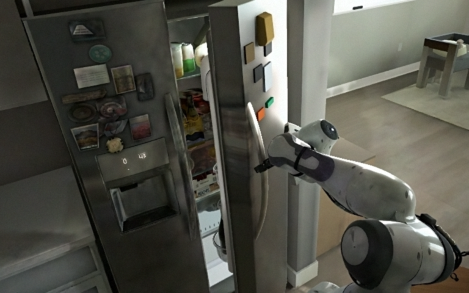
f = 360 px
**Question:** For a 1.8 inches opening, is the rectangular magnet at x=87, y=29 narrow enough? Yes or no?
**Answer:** no

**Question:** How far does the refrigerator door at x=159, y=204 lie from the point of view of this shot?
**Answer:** Roughly 60.4 inches.

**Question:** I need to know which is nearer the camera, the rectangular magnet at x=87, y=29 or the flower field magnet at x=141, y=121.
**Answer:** I'd say the rectangular magnet.

